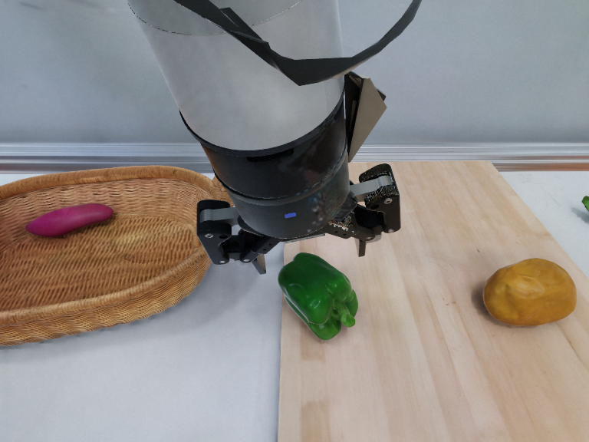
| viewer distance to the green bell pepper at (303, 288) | 34.9 cm |
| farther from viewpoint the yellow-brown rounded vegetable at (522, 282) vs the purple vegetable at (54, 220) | the purple vegetable |
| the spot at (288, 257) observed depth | 46.1 cm |
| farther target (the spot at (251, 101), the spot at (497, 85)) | the spot at (497, 85) |
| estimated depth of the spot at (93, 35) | 73.7 cm |
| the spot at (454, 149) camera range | 84.4 cm |
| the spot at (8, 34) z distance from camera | 73.7 cm |
